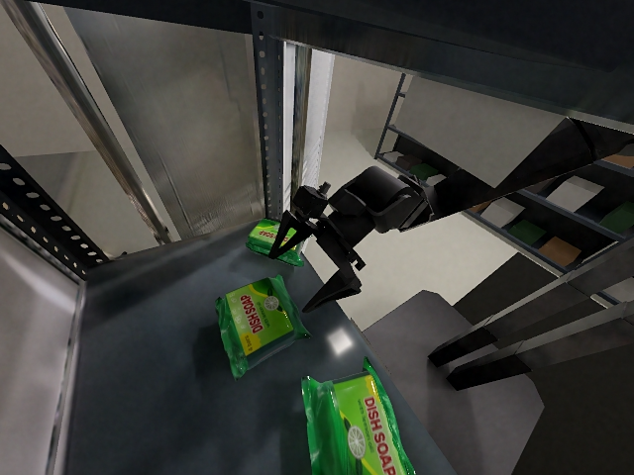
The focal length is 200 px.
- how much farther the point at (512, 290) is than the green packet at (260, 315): 123.4 cm
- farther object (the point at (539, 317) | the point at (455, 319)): The point at (455, 319)
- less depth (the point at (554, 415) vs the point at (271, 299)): The point at (271, 299)
